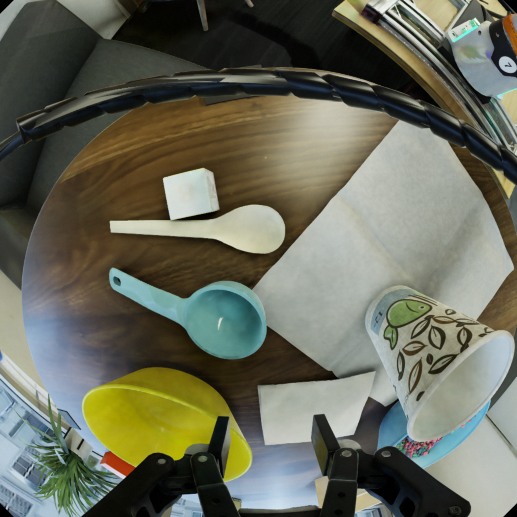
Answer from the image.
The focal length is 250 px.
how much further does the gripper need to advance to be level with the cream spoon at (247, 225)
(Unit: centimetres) approx. 4.7 centimetres
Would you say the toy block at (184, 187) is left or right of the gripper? left
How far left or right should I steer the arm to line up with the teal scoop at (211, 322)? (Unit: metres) 0.047 metres left
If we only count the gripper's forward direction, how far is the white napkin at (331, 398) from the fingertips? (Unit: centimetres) approx. 9.8 centimetres
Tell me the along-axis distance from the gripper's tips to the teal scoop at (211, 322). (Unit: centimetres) approx. 6.7 centimetres
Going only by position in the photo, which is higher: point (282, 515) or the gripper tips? the gripper tips
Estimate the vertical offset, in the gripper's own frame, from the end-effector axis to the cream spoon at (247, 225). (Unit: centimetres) 13.2 centimetres up
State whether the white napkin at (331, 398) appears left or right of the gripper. right
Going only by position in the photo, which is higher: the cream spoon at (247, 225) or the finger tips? the cream spoon at (247, 225)
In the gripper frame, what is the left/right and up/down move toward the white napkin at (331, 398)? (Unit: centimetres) 7.1 centimetres right; 4.1 centimetres down
